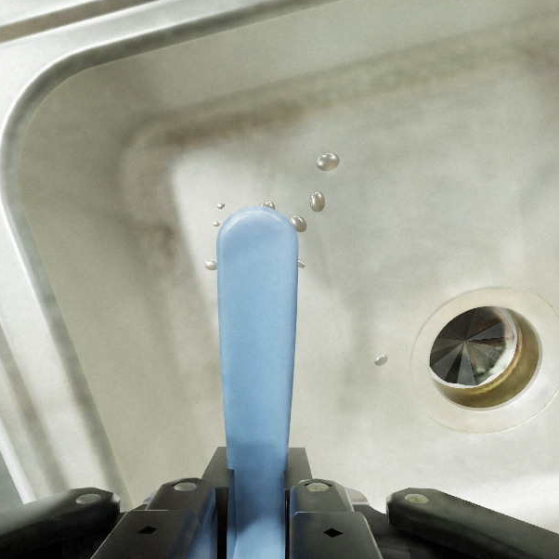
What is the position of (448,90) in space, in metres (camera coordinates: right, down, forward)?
(0.109, -0.122, 0.299)

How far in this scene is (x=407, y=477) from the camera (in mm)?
371

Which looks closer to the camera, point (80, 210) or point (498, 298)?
point (80, 210)

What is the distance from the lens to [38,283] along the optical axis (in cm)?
19.5

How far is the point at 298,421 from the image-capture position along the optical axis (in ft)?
1.176

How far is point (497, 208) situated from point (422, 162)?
6.3 centimetres

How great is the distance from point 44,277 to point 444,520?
17.9 cm

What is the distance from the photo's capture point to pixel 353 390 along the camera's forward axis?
0.354 meters

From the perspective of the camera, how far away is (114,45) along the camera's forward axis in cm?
17.2

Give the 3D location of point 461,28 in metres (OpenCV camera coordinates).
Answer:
(0.100, -0.139, 0.256)

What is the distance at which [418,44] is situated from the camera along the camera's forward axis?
267mm

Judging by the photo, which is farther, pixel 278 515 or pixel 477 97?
pixel 477 97

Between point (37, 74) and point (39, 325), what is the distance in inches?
3.95

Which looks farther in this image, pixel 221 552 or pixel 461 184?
pixel 461 184

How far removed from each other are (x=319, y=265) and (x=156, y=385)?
136 mm

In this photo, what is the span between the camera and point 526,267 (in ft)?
1.090

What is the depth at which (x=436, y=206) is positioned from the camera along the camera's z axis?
12.59 inches

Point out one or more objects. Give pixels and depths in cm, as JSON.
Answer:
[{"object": "blue utensil", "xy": [254, 254], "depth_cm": 9.6}]
